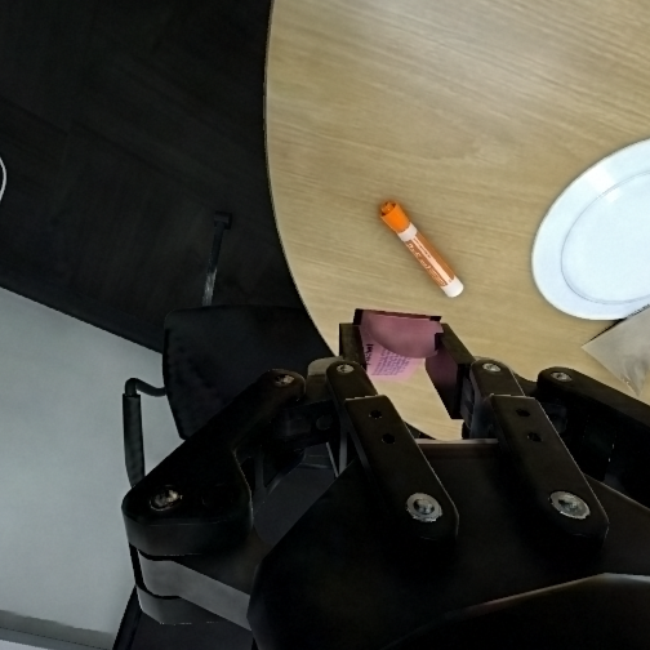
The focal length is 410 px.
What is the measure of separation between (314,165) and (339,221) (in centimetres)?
5.7

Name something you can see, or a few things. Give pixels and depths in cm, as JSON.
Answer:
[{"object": "orange marker", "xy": [421, 250], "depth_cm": 38.6}, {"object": "grey-beige napkin", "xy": [642, 344], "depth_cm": 46.0}, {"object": "pink sweetener packet", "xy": [391, 344], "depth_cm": 15.3}, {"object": "white plate", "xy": [628, 210], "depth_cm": 36.1}]

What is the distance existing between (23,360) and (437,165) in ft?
3.914

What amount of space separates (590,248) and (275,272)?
3.206ft

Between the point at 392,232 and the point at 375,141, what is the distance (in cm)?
8.7

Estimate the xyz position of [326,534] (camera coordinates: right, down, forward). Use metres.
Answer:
(0.000, 0.037, 0.075)

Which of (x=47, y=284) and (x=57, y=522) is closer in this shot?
(x=57, y=522)

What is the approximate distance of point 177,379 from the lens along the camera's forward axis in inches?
35.95

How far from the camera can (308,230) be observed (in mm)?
397

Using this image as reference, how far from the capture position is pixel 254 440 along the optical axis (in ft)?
0.334

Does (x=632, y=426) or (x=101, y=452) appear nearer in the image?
(x=632, y=426)

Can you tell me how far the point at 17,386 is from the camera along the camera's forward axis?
1053 mm

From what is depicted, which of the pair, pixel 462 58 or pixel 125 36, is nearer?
pixel 462 58

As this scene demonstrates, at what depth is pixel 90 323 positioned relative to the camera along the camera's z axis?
1286 mm

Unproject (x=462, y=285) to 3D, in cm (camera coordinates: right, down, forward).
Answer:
(13.9, -4.1, 41.4)

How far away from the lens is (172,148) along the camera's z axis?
1.051 meters

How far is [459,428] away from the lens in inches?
22.28

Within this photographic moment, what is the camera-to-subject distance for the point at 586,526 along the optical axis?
2.70 inches
